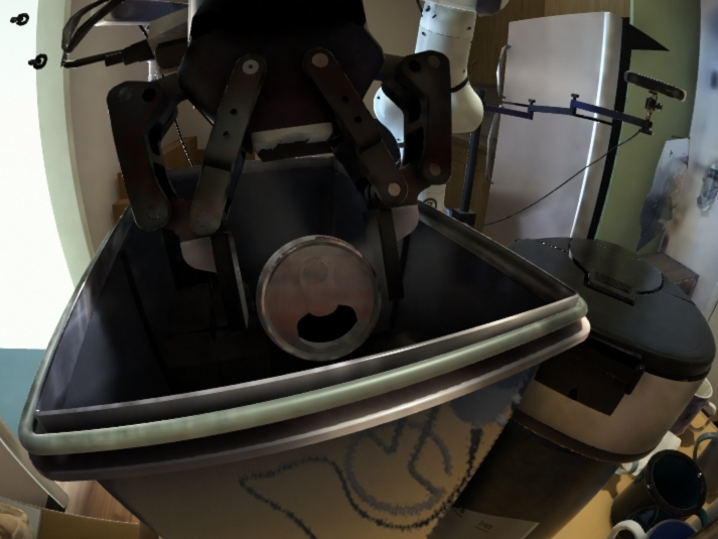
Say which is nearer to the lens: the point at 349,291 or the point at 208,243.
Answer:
The closer one is the point at 208,243.
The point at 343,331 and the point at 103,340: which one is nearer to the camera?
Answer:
The nearer one is the point at 103,340.
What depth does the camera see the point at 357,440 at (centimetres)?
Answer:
The depth is 8.1 centimeters.
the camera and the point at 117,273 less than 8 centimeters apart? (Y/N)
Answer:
N
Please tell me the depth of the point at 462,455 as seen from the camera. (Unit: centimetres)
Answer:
It's roughly 11.6 centimeters from the lens.
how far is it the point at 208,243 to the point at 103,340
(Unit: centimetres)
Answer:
Approximately 5.3 centimeters.
